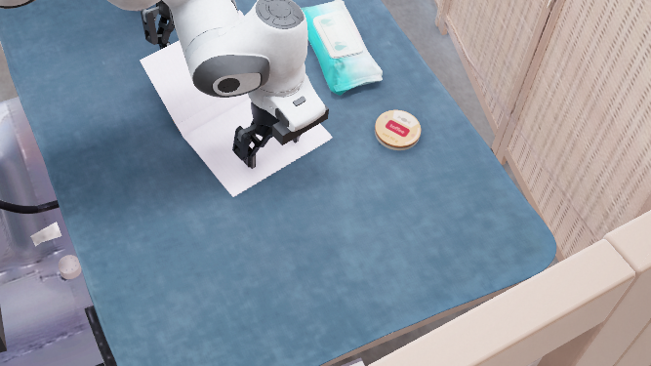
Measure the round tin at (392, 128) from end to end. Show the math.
Actual size ≈ 7.9 cm
Opposite edges: (375, 128), (420, 128)
Apparent size = 420 - 375 = 45 px
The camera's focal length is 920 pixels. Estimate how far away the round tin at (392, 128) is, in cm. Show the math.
Distance from the camera = focal length × actual size / apparent size = 920 × 7.9 / 45 = 161.5 cm
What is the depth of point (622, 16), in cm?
177.7
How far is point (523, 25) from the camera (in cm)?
218.5
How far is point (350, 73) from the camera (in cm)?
162.9
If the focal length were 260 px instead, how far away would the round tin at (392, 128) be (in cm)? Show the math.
Distance from the camera = focal length × actual size / apparent size = 260 × 7.9 / 45 = 45.6 cm
